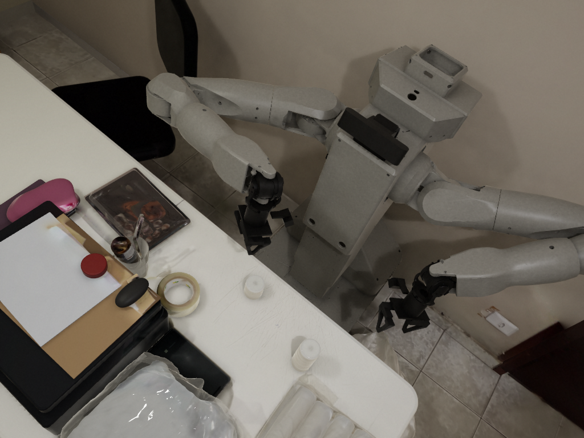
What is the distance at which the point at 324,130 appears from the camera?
1.354 metres

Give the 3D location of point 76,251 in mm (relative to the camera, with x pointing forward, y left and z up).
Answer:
(1148, 528, -79)

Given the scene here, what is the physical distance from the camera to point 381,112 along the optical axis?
124.1cm

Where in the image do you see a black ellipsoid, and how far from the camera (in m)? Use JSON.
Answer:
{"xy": [130, 293], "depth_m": 1.091}

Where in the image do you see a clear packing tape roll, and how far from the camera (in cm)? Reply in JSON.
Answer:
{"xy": [191, 303], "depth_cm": 125.2}

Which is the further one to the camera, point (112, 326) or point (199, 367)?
point (199, 367)

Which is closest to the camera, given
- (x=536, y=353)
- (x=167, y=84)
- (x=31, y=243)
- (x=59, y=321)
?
(x=59, y=321)

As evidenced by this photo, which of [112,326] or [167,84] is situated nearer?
[112,326]

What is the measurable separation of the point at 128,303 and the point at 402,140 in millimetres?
780

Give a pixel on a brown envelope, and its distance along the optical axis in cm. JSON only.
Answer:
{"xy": [106, 319], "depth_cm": 107.7}

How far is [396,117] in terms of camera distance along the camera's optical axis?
1.224 metres

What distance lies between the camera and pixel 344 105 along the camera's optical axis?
1.357m

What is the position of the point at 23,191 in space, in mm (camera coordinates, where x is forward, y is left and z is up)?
(1354, 775, 80)

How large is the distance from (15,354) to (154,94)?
704 mm

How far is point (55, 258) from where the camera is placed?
44.42 inches

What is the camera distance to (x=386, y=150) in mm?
1065

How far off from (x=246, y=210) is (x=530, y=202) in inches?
27.60

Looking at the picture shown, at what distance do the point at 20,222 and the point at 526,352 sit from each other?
1.915 metres

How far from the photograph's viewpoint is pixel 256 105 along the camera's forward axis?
4.278ft

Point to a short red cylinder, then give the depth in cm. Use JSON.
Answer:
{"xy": [98, 262], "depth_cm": 112.2}

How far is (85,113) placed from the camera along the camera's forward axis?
194.5 cm
